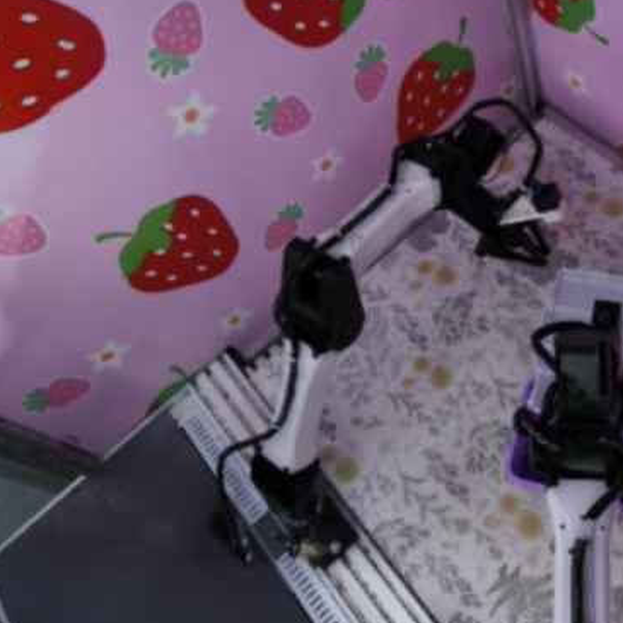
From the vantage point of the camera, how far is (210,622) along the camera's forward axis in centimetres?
113.2

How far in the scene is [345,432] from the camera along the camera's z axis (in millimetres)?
1177

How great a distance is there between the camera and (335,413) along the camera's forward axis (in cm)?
119.7

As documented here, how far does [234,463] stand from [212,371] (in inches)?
6.93

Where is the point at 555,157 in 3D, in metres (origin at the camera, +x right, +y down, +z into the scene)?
(0.431, -0.270, 1.238)

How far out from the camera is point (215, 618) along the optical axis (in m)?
1.131

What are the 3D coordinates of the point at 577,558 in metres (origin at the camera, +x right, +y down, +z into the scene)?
(0.224, 0.209, 0.599)

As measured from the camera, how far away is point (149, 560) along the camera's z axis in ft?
3.980

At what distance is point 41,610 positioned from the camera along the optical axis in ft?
4.100

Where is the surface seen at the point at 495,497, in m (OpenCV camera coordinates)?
(0.268, 0.268, 1.042)

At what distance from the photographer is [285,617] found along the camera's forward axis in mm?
1090

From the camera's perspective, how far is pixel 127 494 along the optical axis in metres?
1.280

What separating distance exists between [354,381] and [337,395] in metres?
0.035

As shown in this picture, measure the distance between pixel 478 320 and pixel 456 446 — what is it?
0.683 ft

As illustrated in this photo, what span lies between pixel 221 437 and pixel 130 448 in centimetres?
16.6

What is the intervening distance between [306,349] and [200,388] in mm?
444

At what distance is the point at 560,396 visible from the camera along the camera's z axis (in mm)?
686
